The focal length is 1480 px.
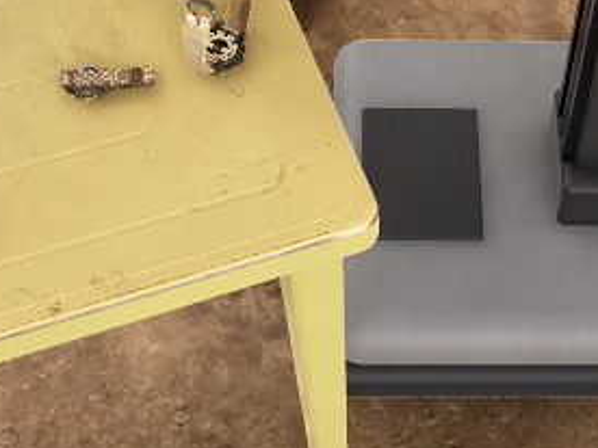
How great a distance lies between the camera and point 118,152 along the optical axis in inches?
50.42

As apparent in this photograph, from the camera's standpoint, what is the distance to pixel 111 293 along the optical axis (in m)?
1.208

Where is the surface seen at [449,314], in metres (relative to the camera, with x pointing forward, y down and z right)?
(1.754, 0.108, 0.178)

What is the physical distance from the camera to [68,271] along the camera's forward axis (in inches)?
48.02

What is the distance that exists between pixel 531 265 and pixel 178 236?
672mm

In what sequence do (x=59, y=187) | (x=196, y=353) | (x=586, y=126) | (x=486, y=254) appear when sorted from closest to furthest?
(x=59, y=187) < (x=586, y=126) < (x=486, y=254) < (x=196, y=353)

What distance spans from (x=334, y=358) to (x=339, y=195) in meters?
0.274

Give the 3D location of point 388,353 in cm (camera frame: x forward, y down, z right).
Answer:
(176.7, 15.5, 10.7)

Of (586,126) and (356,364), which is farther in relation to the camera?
(356,364)

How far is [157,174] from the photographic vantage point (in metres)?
1.268

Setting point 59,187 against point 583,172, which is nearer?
point 59,187

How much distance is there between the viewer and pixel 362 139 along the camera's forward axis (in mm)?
1886

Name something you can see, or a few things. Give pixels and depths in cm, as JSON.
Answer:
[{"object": "brown watch", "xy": [74, 85], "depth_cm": 130.2}]

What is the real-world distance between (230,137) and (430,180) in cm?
60.4

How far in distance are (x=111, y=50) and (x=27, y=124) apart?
0.104m

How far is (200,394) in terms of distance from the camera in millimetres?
1914

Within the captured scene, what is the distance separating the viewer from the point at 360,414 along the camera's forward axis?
189.2 cm

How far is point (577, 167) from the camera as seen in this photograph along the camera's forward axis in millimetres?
1754
